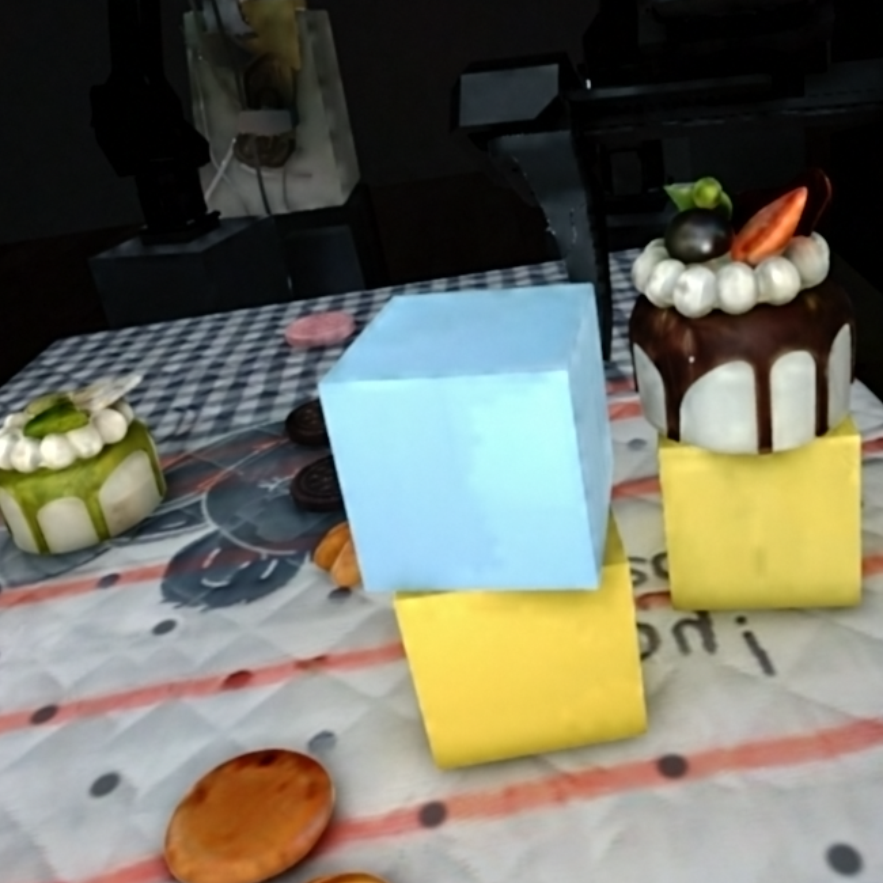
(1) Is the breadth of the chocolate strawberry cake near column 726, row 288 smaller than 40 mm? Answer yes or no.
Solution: No
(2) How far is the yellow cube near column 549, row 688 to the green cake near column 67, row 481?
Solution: About 238 mm
